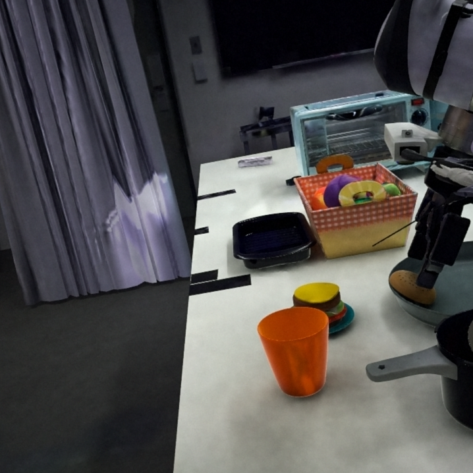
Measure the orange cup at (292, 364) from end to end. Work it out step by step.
True size ≈ 10.0 cm
Edge pixels: (292, 307), (292, 396)
Size in pixels = 396 − 307 = 89 px
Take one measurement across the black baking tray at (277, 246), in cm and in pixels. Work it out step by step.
True size ≈ 14.8 cm
Edge pixels: (233, 246), (312, 232)
Size in pixels = √((312 − 233)² + (246 − 232)²) = 80 px
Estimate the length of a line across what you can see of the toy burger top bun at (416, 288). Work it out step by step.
True size ≈ 6.4 cm
Edge pixels: (393, 273), (434, 300)
Size in pixels = √((434 − 393)² + (300 − 273)²) = 49 px
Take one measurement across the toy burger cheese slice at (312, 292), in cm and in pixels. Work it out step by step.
True size ≈ 6.1 cm
Edge pixels: (293, 292), (337, 292)
Size in pixels = 337 − 293 = 44 px
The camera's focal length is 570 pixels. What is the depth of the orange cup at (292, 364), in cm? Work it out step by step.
Distance = focal length × true size ÷ size in pixels = 570 × 10.0 ÷ 89 = 64.0 cm
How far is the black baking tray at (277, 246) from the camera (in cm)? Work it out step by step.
Distance = focal length × true size ÷ size in pixels = 570 × 14.8 ÷ 80 = 105.5 cm
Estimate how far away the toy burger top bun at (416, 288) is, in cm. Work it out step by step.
Distance = focal length × true size ÷ size in pixels = 570 × 6.4 ÷ 49 = 74.4 cm
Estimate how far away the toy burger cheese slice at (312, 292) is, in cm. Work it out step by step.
Distance = focal length × true size ÷ size in pixels = 570 × 6.1 ÷ 44 = 79.0 cm
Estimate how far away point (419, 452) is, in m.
0.515
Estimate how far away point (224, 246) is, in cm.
115.7
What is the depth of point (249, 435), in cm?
57.9
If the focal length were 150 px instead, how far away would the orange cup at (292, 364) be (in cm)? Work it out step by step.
Distance = focal length × true size ÷ size in pixels = 150 × 10.0 ÷ 89 = 16.9 cm
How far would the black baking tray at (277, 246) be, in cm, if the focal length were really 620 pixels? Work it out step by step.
Distance = focal length × true size ÷ size in pixels = 620 × 14.8 ÷ 80 = 114.7 cm
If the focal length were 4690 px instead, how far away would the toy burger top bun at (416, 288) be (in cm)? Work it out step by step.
Distance = focal length × true size ÷ size in pixels = 4690 × 6.4 ÷ 49 = 612.6 cm
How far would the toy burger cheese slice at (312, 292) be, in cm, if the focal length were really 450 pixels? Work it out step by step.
Distance = focal length × true size ÷ size in pixels = 450 × 6.1 ÷ 44 = 62.4 cm
